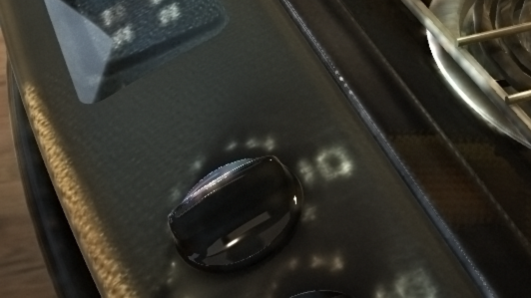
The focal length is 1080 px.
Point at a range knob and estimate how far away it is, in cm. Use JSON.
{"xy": [221, 226], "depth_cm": 40.9}
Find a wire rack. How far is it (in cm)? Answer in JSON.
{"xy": [456, 46], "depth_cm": 48.1}
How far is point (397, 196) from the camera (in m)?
0.411
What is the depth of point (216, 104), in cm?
48.0
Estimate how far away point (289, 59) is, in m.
0.487
